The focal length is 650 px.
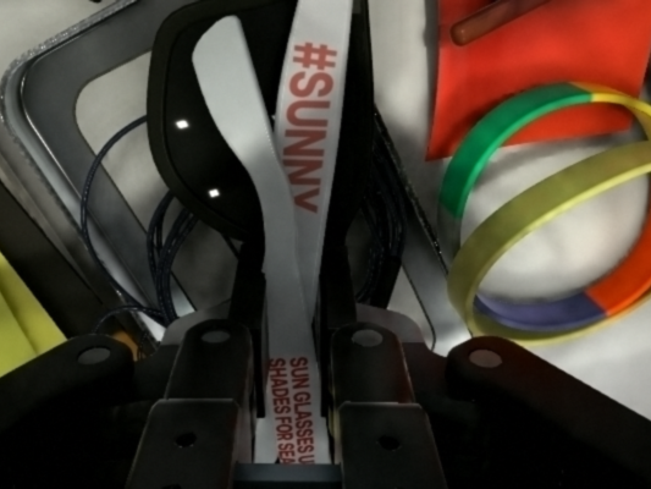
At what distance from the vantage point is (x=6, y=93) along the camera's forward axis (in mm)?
158

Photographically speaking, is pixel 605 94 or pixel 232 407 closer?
pixel 232 407

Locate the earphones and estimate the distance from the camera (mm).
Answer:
(163,289), 174 mm

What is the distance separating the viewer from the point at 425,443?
0.080 m

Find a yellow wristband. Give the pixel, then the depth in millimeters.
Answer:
(500, 231), 146 millimeters

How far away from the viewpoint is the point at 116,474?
0.105 metres

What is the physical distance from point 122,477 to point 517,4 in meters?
0.121

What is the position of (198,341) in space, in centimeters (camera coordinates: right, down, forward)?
(-2.1, 1.6, 10.7)

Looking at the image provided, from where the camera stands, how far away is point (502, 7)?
13.9 cm

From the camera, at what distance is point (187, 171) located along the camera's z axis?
14.8cm

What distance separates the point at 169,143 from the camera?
144mm

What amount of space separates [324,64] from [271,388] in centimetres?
7.0

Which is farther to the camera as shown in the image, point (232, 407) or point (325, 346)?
point (325, 346)

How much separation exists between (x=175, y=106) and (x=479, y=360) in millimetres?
83

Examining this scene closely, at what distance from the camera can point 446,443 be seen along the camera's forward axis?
0.359ft

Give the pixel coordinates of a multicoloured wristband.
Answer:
[633, 280]

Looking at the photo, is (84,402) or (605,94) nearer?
(84,402)

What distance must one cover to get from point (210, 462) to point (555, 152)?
0.134 m

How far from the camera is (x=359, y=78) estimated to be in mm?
136

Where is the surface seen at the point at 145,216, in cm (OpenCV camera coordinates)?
(-5.0, -0.8, 17.8)
